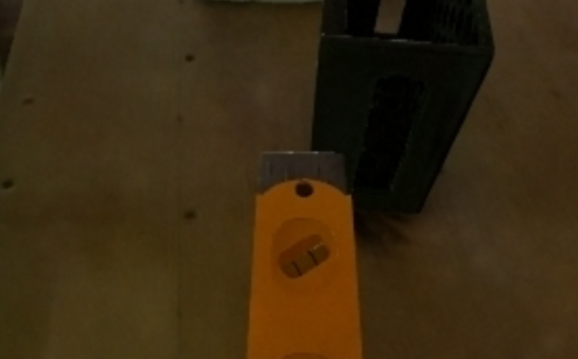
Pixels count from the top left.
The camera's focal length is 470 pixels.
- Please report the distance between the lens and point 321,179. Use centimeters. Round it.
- 21 centimeters
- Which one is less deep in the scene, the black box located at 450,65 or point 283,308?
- point 283,308
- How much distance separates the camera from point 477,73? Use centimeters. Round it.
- 22 centimeters
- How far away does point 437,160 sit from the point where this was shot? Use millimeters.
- 272 millimeters
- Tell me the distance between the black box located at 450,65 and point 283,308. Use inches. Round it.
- 5 inches
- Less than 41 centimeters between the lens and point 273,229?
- yep
